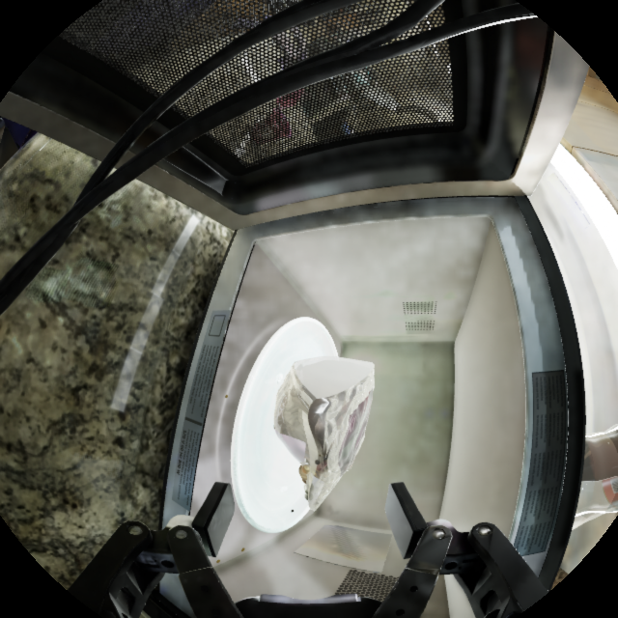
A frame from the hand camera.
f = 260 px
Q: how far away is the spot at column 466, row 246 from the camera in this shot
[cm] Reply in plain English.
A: The estimated depth of the spot at column 466, row 246 from the camera is 18.9 cm.
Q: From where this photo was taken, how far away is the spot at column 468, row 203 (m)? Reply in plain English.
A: The spot at column 468, row 203 lies at roughly 0.158 m from the camera.
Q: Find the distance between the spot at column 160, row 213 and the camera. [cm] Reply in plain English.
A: The spot at column 160, row 213 appears at a camera distance of 18.7 cm.
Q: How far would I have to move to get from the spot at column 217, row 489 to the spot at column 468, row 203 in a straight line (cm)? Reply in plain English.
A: The Euclidean distance from the spot at column 217, row 489 to the spot at column 468, row 203 measures 24.3 cm.
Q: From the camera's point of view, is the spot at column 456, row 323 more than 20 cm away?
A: Yes.
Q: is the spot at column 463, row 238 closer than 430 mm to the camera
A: Yes.
